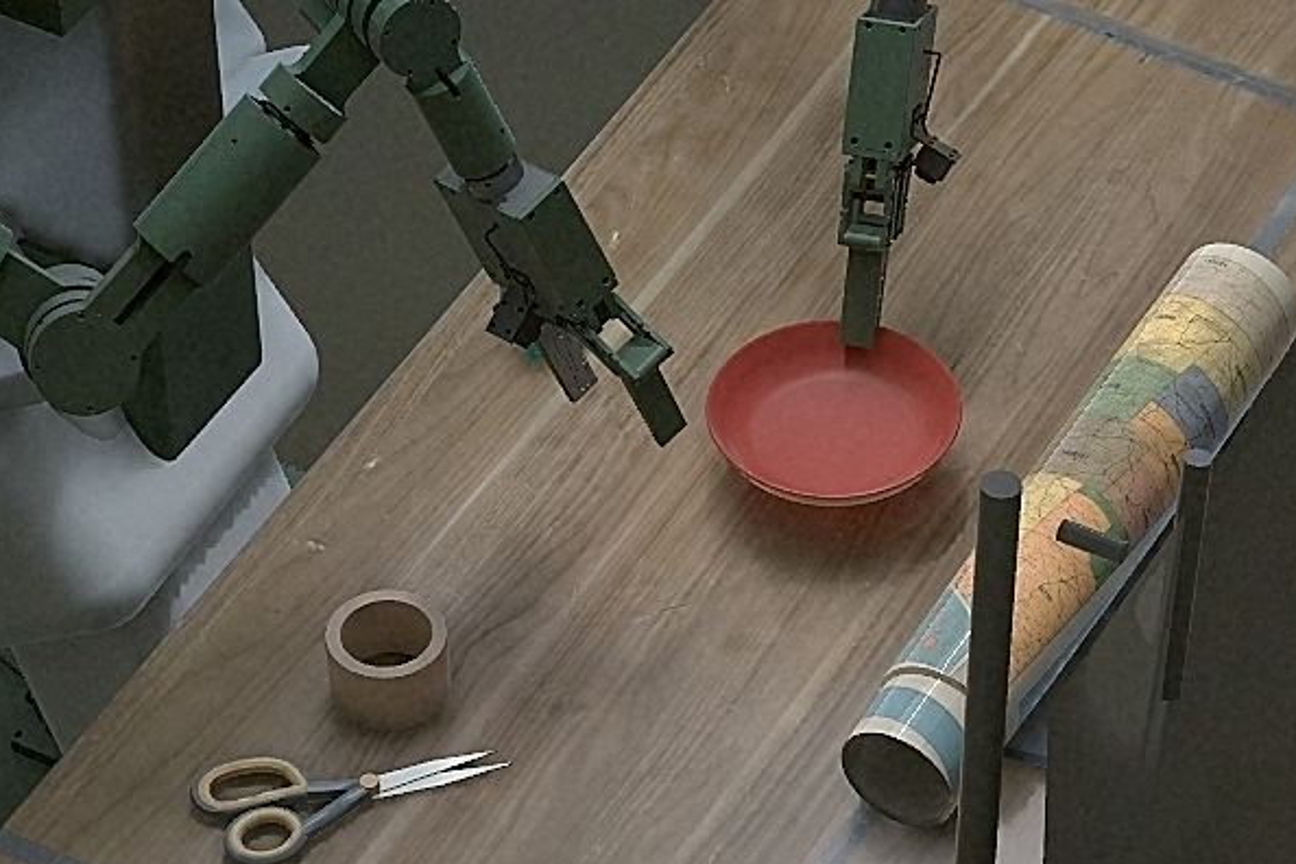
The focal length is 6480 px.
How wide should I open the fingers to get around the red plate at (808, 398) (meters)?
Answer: 0.17
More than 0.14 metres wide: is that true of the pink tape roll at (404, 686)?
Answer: No
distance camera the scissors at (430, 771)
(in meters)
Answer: 4.18
